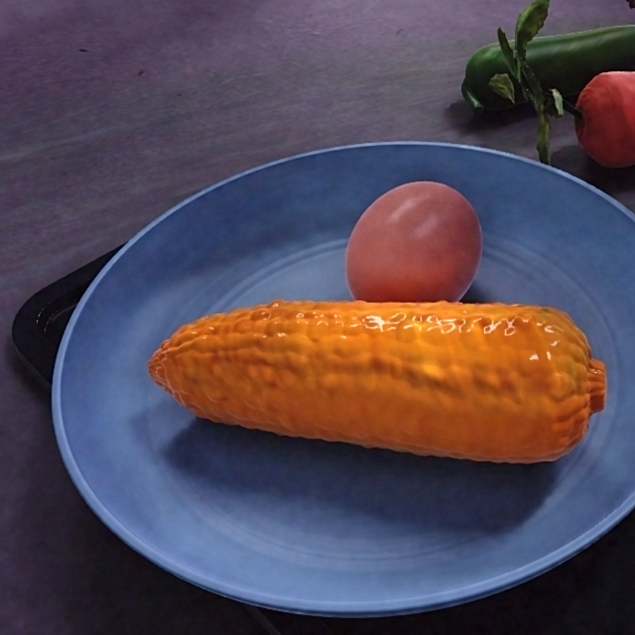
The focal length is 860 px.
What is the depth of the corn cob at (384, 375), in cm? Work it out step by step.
Real size ~ 13.3 cm
Edges: (147, 363), (606, 388)
Apparent size = sqrt((606 - 147)**2 + (388 - 363)**2) = 460 px
Depth = focal length * real size / apparent size = 860 * 13.3 / 460 = 24.9 cm
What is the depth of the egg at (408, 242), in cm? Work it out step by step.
Real size ~ 4.5 cm
Edges: (348, 242), (481, 242)
Apparent size = 481 - 348 = 133 px
Depth = focal length * real size / apparent size = 860 * 4.5 / 133 = 29.1 cm
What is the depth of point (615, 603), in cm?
23.5
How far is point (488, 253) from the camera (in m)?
0.331
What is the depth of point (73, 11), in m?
0.541
